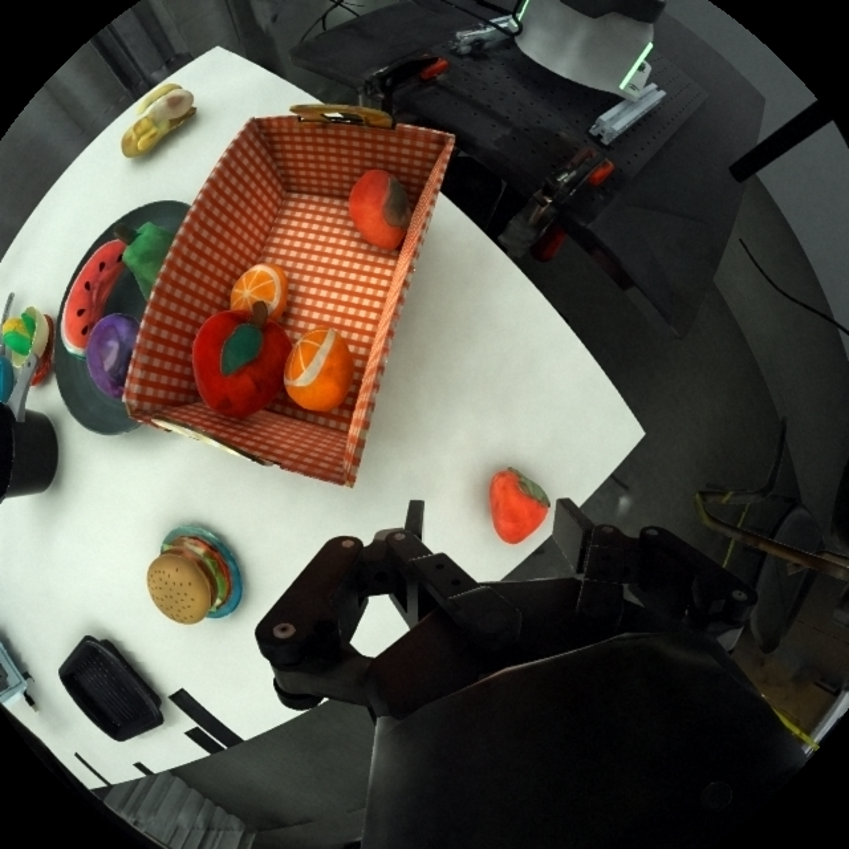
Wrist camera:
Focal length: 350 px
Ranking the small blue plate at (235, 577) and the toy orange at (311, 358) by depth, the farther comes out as the small blue plate.
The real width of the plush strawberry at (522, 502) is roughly 5.1 centimetres.
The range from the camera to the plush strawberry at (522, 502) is 24.7 centimetres.
